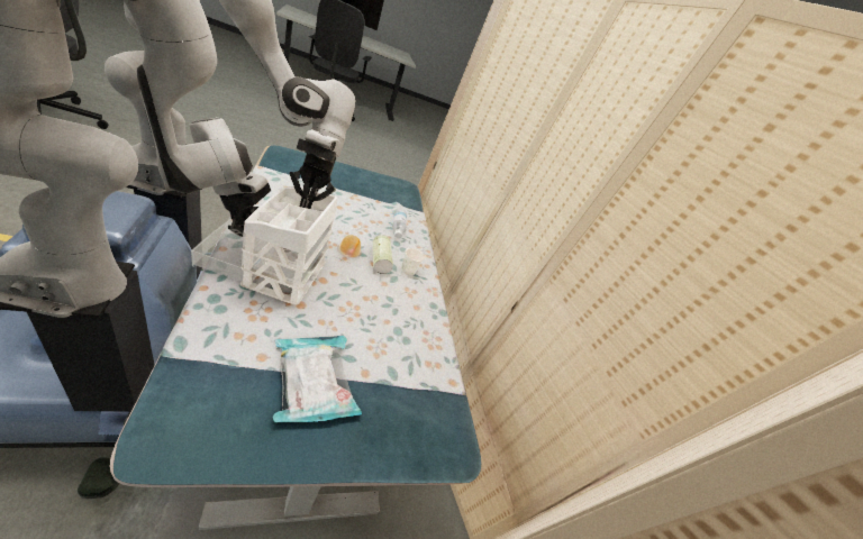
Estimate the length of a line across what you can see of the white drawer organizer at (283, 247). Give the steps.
Actual size ≈ 28.8 cm
Opposite edges: (247, 288), (282, 188)
Size in the image = sqrt((282 - 247)^2 + (288 - 188)^2) = 106 px
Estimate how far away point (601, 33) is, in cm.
108.4
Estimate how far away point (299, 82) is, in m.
0.847
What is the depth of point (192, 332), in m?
0.801
